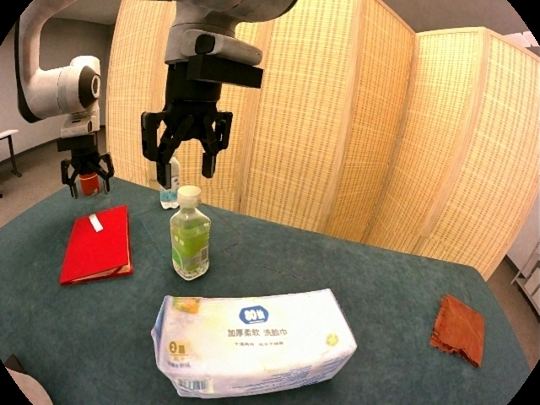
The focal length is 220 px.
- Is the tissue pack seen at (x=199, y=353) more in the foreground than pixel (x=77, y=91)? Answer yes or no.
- yes
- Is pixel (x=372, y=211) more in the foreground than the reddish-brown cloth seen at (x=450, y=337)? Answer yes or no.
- no
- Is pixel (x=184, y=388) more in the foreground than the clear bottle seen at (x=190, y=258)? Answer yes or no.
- yes
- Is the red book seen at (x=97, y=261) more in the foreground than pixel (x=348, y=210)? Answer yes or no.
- yes
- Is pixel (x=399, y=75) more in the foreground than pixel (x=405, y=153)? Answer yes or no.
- yes
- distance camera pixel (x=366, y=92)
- 84.1 centimeters
